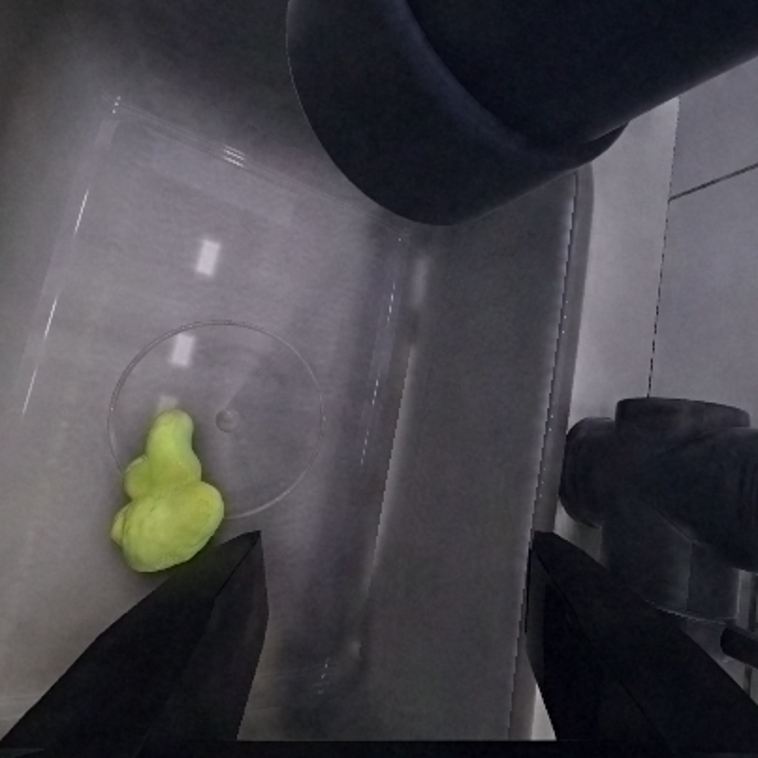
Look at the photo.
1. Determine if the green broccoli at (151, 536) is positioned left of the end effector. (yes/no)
yes
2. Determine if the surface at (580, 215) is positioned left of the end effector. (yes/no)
no
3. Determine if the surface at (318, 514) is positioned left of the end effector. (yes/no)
yes
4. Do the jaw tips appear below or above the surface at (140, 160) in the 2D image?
below
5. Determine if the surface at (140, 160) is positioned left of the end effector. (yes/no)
yes
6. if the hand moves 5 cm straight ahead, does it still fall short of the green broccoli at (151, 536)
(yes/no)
no
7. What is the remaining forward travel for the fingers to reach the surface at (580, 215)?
57 mm
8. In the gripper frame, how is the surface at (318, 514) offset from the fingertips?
left: 29 mm / down: 17 mm / forward: 64 mm
